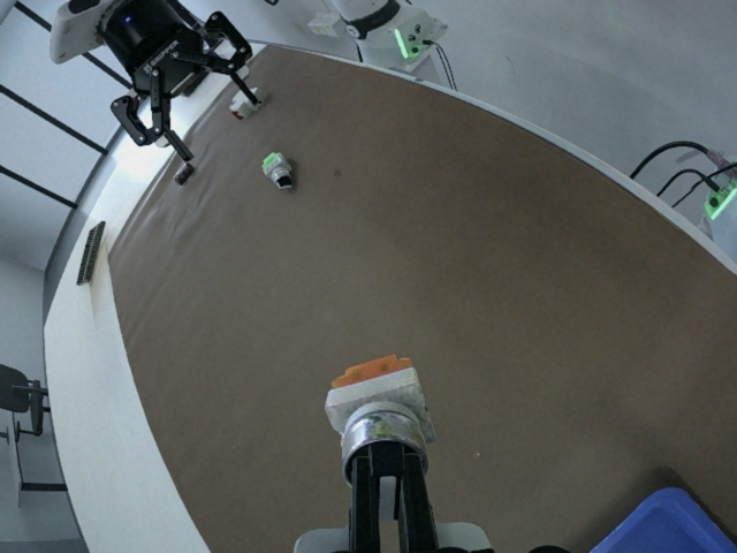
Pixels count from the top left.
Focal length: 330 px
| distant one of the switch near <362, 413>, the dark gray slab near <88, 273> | The dark gray slab |
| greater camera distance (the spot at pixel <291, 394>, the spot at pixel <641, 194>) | The spot at pixel <291, 394> |
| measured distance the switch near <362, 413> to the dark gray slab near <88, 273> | 119.9 cm |
